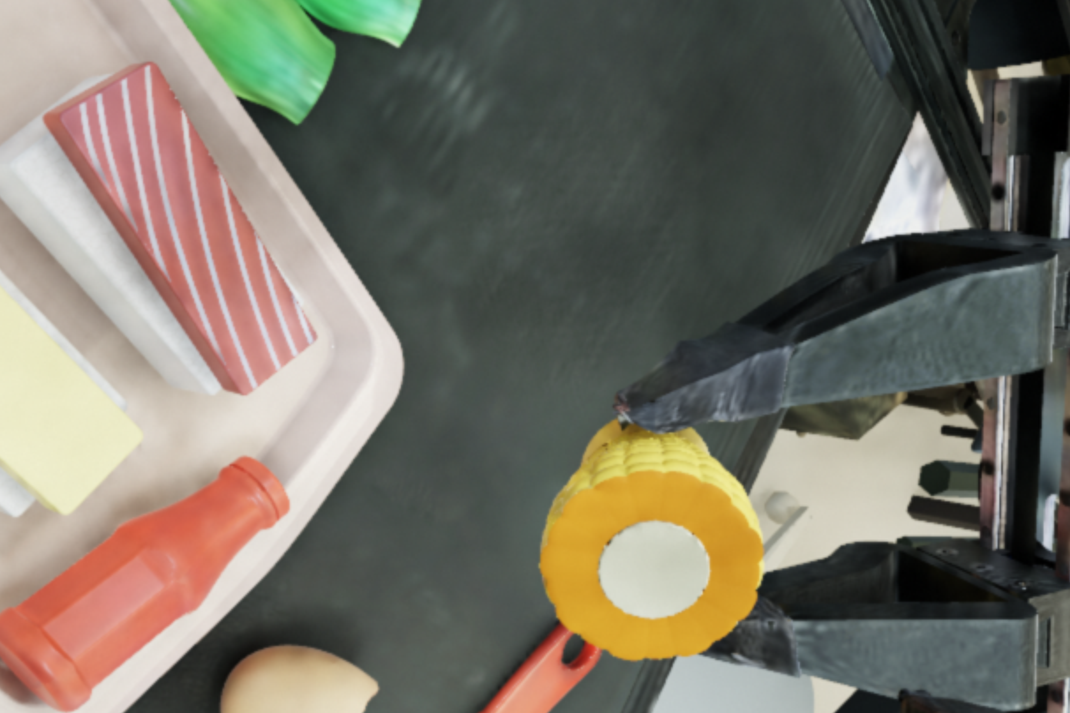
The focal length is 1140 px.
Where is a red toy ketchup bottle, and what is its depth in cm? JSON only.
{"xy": [143, 590], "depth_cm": 27.7}
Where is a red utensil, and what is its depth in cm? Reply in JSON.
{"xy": [532, 676], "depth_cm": 42.2}
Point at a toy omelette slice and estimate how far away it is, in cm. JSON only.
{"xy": [13, 373], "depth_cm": 24.2}
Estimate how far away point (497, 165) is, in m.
0.381
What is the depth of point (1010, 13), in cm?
80.2
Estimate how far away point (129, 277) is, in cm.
26.8
